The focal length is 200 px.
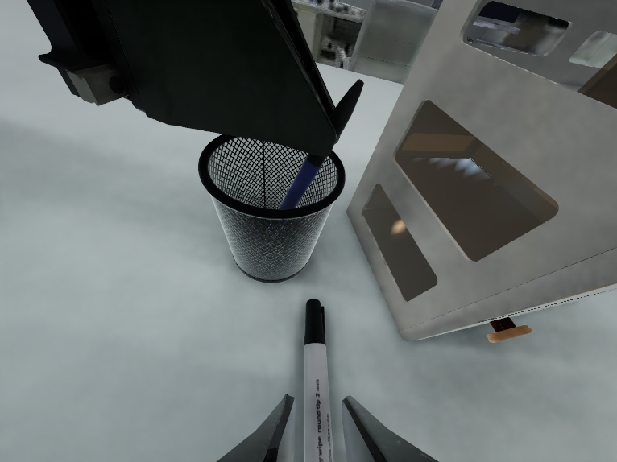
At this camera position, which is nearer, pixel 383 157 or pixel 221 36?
pixel 221 36

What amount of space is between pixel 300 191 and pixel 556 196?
0.370 ft

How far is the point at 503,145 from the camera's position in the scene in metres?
0.090

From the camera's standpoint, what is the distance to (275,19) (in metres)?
0.068

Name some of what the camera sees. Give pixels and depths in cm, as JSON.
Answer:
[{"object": "white marker", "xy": [316, 351], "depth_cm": 13.5}, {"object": "blue pen", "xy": [300, 185], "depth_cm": 12.5}]

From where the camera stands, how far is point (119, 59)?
0.073 m

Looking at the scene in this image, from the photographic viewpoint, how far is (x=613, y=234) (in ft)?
0.211

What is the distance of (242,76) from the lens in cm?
7.7

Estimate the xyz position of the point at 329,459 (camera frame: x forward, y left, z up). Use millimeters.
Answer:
(103, -11, -117)

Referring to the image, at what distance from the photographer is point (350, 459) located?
7.5 cm

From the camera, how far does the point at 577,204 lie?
71 mm

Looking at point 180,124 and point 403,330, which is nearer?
point 180,124

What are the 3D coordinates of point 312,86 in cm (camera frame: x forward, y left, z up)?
(8.3, -0.2, 6.0)

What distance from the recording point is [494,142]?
9.4 centimetres

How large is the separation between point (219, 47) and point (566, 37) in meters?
0.230

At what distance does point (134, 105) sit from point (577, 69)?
30.4cm

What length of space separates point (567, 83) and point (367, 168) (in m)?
0.171

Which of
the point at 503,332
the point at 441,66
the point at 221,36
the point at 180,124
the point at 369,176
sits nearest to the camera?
the point at 221,36
